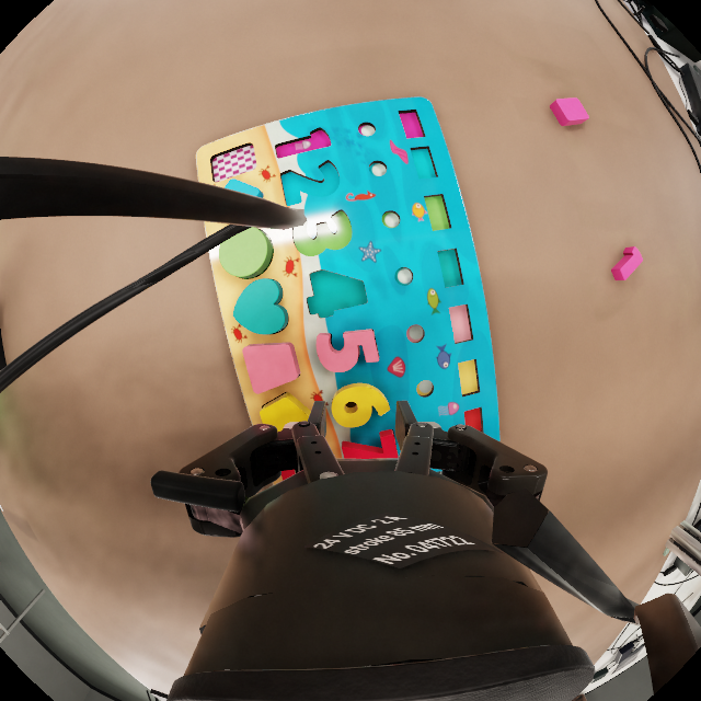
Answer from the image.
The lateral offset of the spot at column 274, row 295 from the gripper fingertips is fifty-four millimetres left.
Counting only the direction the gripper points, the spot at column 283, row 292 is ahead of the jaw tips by twenty-one millimetres.
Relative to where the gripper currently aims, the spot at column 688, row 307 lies three hundred seventy-one millimetres right and eighty-eight millimetres up.
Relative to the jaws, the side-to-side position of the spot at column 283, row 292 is fifty-one millimetres left.
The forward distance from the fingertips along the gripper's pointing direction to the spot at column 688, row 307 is twenty-two millimetres.
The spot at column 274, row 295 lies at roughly one hundred ninety-three millimetres from the camera.
